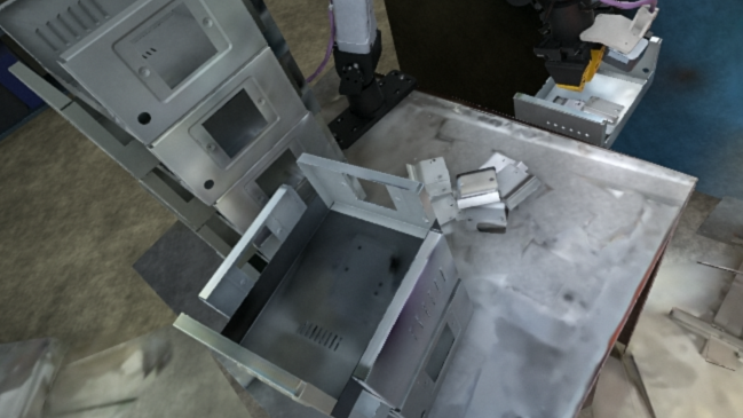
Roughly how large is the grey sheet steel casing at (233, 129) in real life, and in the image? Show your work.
Physical span ≈ 15.9 cm
Edge pixels: (172, 179), (291, 83)
Apparent span = √((291 - 172)² + (179 - 83)²) = 153 px
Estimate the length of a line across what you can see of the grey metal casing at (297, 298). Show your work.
Physical span ≈ 21.2 cm
Edge pixels: (257, 377), (366, 168)
Apparent span = √((366 - 257)² + (377 - 168)²) = 236 px
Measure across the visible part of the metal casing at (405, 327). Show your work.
Physical span ≈ 15.3 cm
Edge pixels: (372, 396), (447, 245)
Apparent span = √((447 - 372)² + (396 - 245)²) = 169 px
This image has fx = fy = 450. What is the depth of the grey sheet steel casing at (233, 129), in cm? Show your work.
Distance = focal length × physical span / apparent span = 450 × 15.9 / 153 = 46.8 cm
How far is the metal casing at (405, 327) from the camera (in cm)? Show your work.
Distance = focal length × physical span / apparent span = 450 × 15.3 / 169 = 40.7 cm
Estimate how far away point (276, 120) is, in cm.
50.3
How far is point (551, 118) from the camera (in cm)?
73.1
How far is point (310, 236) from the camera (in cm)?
54.3
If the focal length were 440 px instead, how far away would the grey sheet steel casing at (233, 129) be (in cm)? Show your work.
Distance = focal length × physical span / apparent span = 440 × 15.9 / 153 = 45.7 cm
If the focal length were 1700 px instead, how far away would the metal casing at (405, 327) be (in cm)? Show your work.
Distance = focal length × physical span / apparent span = 1700 × 15.3 / 169 = 153.9 cm
